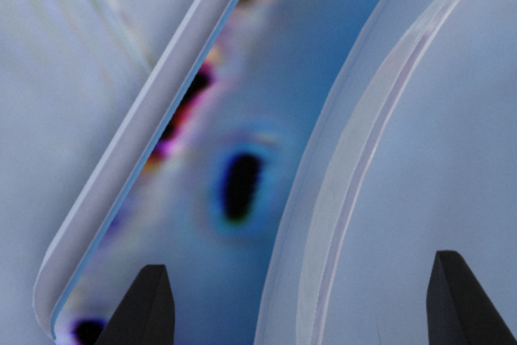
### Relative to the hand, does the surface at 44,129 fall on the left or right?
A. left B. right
A

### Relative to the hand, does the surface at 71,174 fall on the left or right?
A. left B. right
A

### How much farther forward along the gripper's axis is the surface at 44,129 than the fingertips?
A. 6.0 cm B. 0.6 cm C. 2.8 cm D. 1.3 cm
A

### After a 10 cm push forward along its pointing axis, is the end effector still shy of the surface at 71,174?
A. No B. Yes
A

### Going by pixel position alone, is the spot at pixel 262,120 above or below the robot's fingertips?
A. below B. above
B

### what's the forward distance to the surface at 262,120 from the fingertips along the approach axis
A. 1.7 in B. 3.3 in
A

